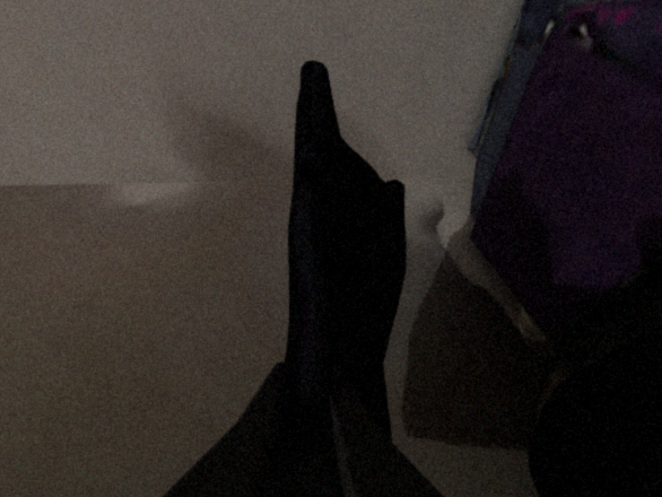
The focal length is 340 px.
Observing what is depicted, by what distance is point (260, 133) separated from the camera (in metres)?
0.492

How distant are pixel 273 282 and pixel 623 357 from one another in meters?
0.348

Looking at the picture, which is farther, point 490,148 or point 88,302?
point 88,302

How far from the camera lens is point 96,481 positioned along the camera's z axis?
0.329 m

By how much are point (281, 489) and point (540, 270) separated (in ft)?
1.096

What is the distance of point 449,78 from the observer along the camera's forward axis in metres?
0.424

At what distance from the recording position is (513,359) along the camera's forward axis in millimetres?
392

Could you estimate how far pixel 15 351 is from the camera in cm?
40.8

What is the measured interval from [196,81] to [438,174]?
0.382 metres

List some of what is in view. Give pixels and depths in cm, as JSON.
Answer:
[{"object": "purple garment", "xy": [632, 92], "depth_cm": 23.5}]

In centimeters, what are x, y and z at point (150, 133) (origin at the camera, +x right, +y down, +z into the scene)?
(-27.8, -17.6, 49.4)

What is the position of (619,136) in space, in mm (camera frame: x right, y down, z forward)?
(196, -77, 246)

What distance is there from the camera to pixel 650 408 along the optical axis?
21.0 centimetres

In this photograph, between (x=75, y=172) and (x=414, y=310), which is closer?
(x=414, y=310)

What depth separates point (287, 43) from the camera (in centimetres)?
39.0

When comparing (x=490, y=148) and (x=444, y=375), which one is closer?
(x=444, y=375)

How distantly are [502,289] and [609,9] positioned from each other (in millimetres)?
291

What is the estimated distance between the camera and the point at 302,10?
1.191 feet
